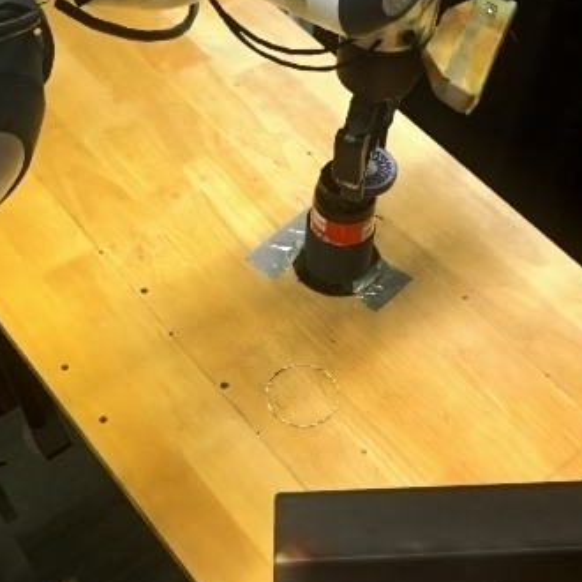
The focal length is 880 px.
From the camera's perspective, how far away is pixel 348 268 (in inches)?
39.90

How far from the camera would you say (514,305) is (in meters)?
1.03

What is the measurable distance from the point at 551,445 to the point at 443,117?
81.8 centimetres

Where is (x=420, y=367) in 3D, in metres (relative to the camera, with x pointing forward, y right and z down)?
(0.969, 0.145, 0.086)

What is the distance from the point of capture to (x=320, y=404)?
0.94m

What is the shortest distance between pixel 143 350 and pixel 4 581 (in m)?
0.29

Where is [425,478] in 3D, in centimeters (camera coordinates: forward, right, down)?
(88.1, 13.9, 19.3)

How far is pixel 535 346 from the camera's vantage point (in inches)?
39.05

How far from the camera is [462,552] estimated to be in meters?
0.30

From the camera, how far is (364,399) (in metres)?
0.94

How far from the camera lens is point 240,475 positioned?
0.88 m

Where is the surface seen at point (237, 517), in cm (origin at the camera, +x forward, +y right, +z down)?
(84.9, -5.3, 22.5)

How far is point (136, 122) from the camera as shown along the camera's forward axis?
120.1cm

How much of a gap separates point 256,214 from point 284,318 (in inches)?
6.36

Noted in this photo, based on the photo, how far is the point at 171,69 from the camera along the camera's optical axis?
1.27 meters
